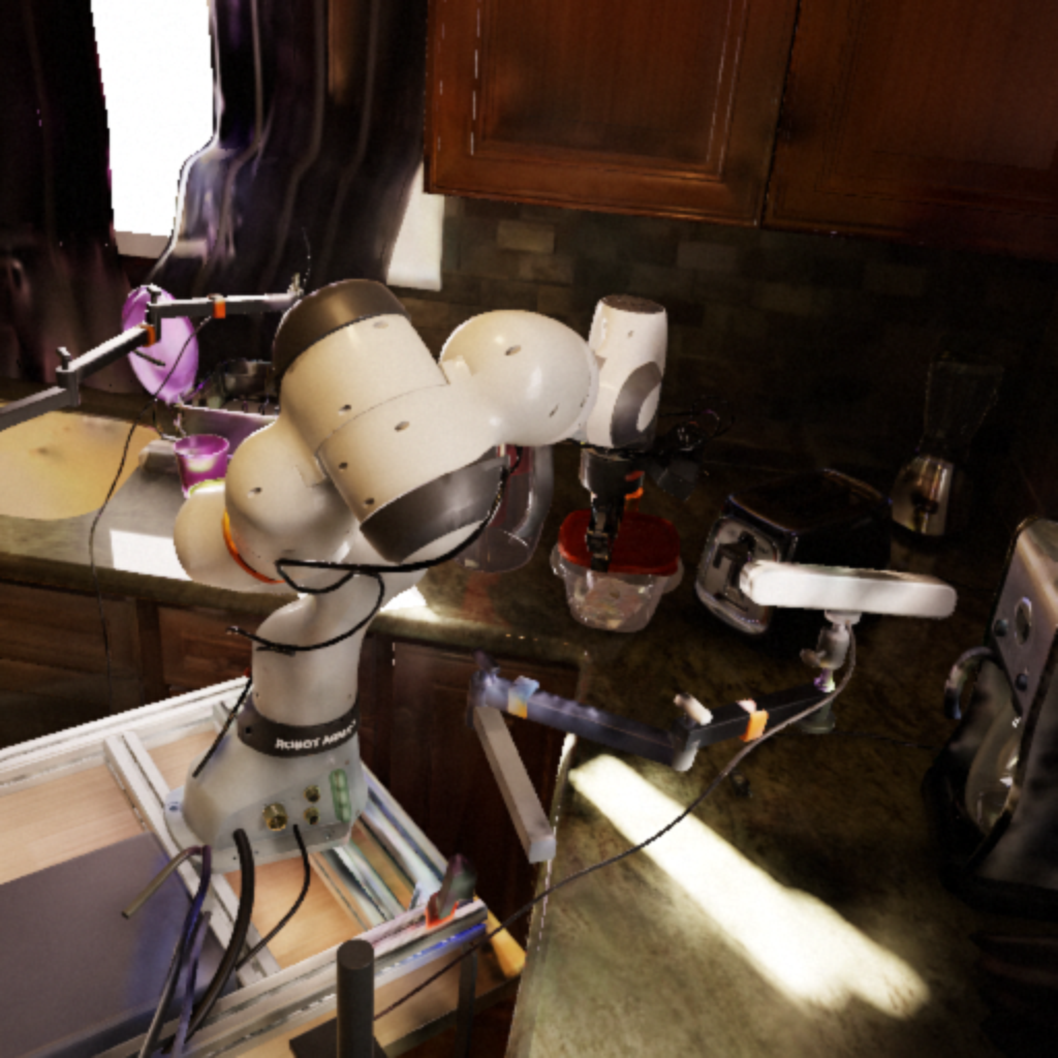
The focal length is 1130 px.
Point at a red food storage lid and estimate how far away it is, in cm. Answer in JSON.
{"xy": [658, 550], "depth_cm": 146.6}
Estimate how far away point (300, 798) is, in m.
1.21
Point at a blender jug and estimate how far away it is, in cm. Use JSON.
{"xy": [961, 412], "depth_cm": 171.6}
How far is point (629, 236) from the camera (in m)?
1.86
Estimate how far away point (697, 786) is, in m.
1.25
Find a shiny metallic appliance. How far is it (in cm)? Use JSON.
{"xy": [930, 470], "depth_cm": 177.1}
